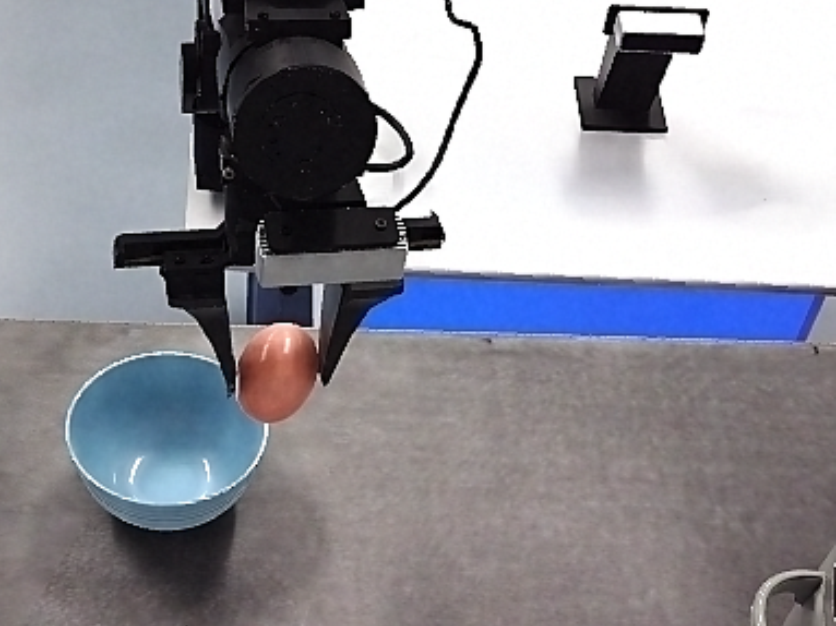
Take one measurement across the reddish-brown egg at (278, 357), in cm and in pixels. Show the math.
Physical span ≈ 5.4 cm
Edge pixels: (278, 322), (278, 422)
Span in pixels = 422 - 322 = 100 px
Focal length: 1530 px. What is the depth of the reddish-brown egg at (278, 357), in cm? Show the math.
Depth = focal length × physical span / span in pixels = 1530 × 5.4 / 100 = 82.6 cm
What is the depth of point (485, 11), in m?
1.254
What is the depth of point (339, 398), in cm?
98.9
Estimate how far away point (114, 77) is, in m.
2.428
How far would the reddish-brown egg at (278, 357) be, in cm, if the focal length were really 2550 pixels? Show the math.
Depth = focal length × physical span / span in pixels = 2550 × 5.4 / 100 = 137.7 cm
